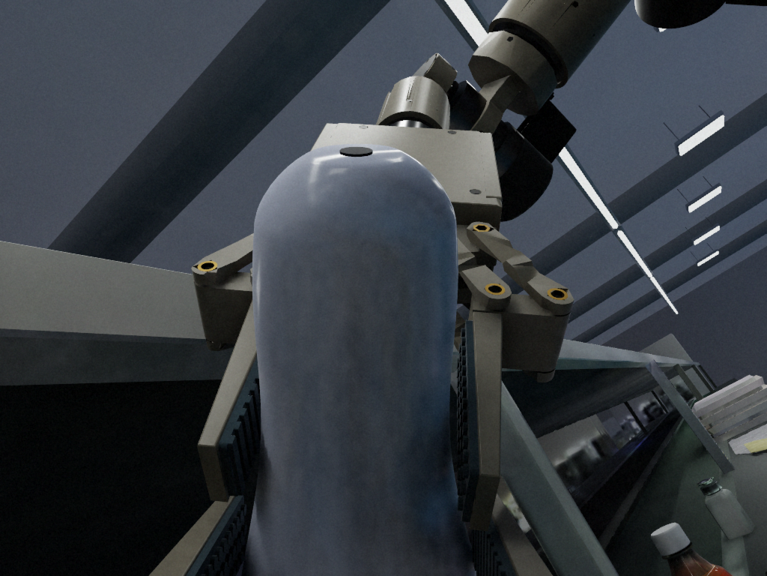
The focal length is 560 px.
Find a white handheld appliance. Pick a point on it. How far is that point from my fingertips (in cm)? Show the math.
Where the fingertips would meet: at (360, 513), depth: about 17.3 cm
White handheld appliance: at (329, 437), depth: about 12.0 cm
Ahead = object depth - fingertip depth = 12.0 - 17.3 = -5.3 cm
Right of the fingertips: about -0.5 cm
Down from the fingertips: about -3.8 cm
Total distance = sqrt(ahead^2 + right^2 + down^2) = sqrt((-5.3)^2 + (-0.5)^2 + (-3.8)^2) = 6.5 cm
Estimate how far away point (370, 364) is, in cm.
11.1
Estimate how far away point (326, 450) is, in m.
0.12
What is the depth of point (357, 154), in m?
0.10
